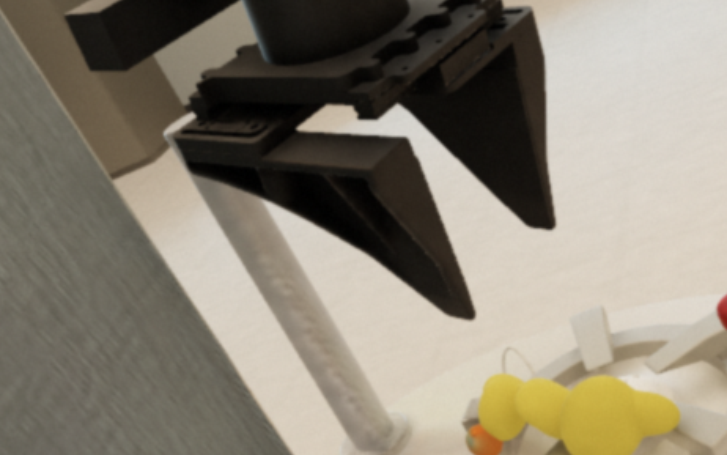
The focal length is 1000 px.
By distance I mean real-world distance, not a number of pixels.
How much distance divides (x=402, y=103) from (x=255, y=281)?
136 millimetres

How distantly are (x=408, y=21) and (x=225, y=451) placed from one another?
243 millimetres

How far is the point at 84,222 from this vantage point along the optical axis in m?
0.448

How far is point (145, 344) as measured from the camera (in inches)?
18.10

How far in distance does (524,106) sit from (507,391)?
137 millimetres

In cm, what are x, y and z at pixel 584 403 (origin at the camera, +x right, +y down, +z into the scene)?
(8.7, 6.9, 39.7)

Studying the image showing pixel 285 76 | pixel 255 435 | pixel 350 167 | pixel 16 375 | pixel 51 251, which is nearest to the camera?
pixel 350 167

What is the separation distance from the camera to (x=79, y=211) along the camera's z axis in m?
0.448

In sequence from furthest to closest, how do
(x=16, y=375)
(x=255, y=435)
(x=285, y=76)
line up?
(x=255, y=435) > (x=16, y=375) > (x=285, y=76)

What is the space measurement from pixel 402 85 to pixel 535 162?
0.257 feet

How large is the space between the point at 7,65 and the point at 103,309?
0.382 feet

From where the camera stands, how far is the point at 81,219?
447 mm

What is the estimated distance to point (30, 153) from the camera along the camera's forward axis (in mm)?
432

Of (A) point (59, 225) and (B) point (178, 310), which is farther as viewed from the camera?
(B) point (178, 310)

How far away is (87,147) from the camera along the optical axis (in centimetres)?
46.5

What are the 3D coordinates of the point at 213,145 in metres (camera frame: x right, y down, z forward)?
(-0.055, -0.030, 0.359)

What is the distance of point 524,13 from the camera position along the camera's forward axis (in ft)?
1.204

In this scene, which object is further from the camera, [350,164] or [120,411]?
[120,411]

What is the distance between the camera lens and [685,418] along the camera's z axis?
1.327 feet

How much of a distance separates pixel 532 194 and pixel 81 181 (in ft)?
0.677

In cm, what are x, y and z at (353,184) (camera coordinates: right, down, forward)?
(-0.4, -1.5, 33.9)

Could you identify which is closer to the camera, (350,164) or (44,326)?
(350,164)

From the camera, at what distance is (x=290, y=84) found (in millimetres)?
339
